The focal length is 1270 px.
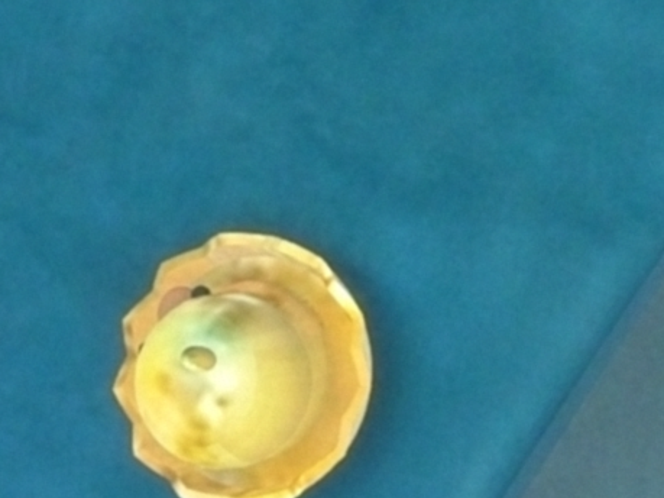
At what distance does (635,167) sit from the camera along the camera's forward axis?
219mm

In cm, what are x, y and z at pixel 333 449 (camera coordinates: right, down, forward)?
(0.0, 3.4, 21.9)

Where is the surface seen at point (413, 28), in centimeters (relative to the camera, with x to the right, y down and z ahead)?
(1.5, -4.2, 23.9)

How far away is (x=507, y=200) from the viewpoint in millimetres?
228

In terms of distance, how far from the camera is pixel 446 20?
0.237 m

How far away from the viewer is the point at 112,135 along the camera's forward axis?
263 mm

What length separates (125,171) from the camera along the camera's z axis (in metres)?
0.261

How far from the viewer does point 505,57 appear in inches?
9.10

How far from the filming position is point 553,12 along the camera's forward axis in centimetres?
22.9

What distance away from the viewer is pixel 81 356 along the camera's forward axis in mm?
259

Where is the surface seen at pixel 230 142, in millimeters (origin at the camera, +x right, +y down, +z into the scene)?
(-20, -21, 252)

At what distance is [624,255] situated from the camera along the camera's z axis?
0.218 m
